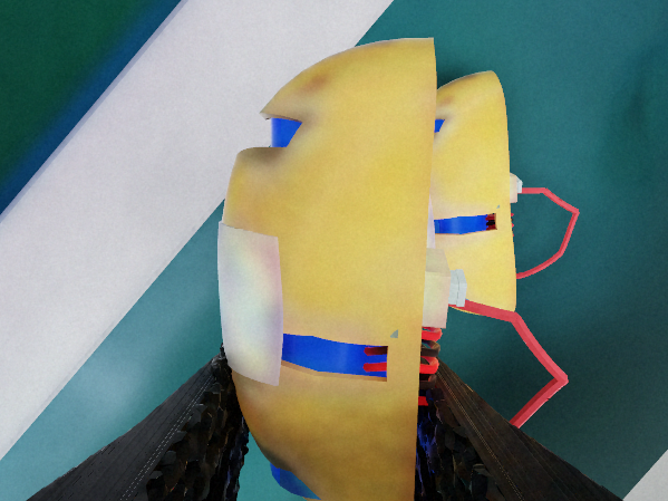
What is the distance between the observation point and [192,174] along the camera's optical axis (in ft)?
0.493

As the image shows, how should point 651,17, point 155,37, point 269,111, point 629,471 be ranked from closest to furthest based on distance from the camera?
point 269,111, point 155,37, point 651,17, point 629,471

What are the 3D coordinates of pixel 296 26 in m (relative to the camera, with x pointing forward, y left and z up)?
(0.144, 0.013, 0.075)

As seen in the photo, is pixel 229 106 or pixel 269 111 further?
pixel 229 106

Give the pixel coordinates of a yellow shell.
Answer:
[310, 338]

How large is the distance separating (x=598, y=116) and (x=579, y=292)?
79 mm

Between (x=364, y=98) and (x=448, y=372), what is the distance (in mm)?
49

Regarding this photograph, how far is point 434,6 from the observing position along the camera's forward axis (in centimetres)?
15.4

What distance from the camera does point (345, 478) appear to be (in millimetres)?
77

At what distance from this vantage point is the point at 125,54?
14.7cm

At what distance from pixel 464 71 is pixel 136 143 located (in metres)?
0.120

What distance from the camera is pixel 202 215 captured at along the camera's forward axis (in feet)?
0.508

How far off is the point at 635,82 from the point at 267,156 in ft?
0.611

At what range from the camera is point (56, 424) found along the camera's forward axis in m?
0.168

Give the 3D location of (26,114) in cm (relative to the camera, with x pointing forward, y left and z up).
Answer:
(14.6, 10.2, 4.5)

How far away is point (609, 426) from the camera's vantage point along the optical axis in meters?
0.231

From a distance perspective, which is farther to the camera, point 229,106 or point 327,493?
point 229,106

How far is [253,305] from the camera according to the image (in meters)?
0.073
